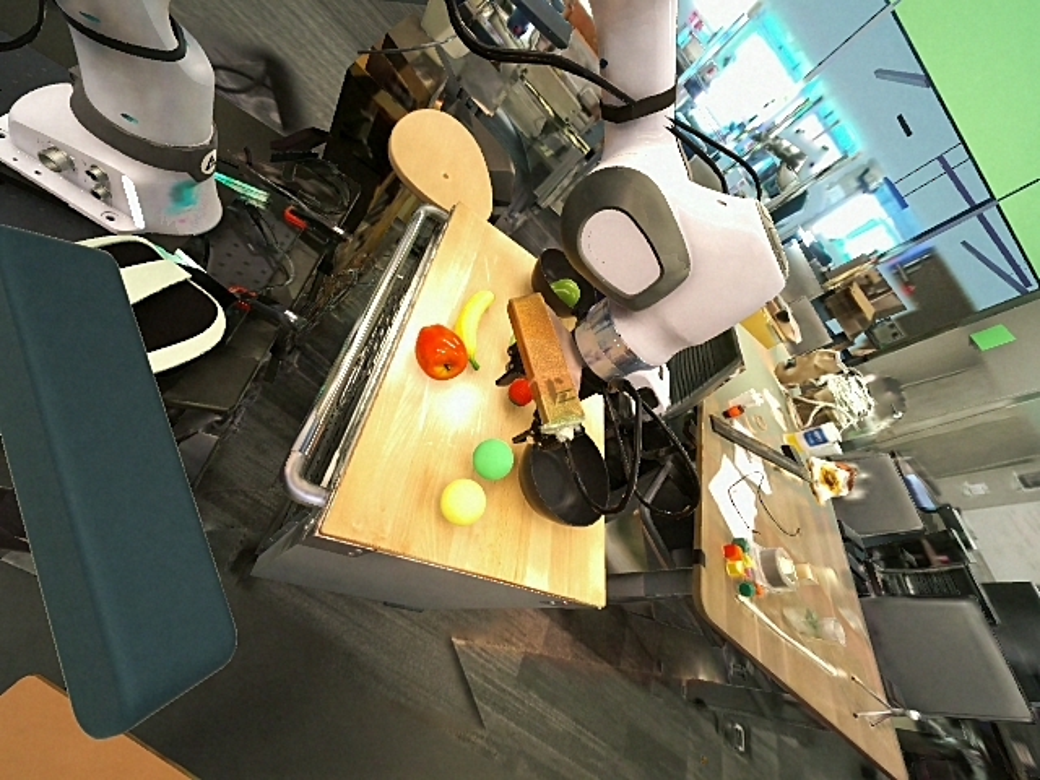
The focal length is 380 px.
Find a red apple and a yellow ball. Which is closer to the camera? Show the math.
Red apple: at (439, 364), depth: about 53.7 cm
Yellow ball: at (470, 502), depth: about 47.3 cm
Depths: 47.3 < 53.7
Answer: yellow ball
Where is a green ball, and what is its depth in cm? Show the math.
Position in the image: (488, 454)
Edge pixels: (493, 438), (493, 479)
Span in the image = 479 - 438 = 41 px
Real span: about 5.7 cm
Distance = focal length * real span / span in the image = 380 * 5.7 / 41 = 52.8 cm
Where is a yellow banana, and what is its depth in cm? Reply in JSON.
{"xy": [467, 327], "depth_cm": 62.8}
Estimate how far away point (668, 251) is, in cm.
27.4
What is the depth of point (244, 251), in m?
0.62
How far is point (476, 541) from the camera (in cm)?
51.8
